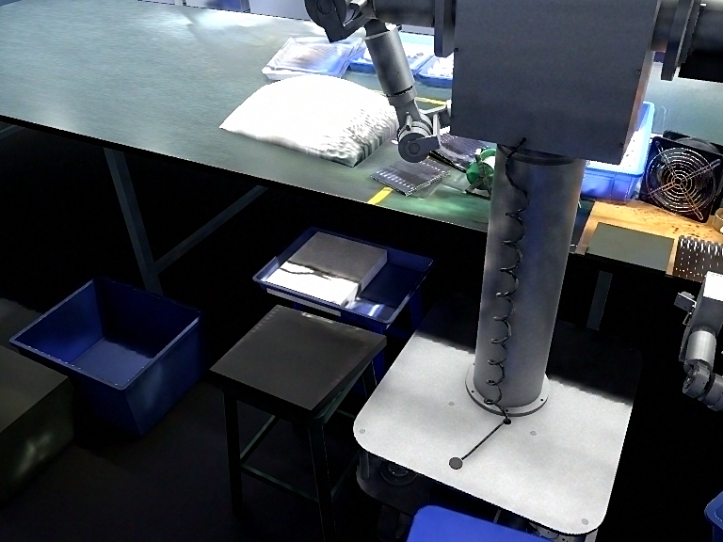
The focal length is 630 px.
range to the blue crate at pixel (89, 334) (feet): 7.3
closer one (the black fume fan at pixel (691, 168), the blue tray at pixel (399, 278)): black fume fan
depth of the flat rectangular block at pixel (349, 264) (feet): 5.6
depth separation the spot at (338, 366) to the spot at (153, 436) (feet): 1.6
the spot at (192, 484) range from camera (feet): 5.8
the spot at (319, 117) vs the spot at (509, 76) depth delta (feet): 2.6
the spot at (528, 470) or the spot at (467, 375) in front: spot at (528, 470)
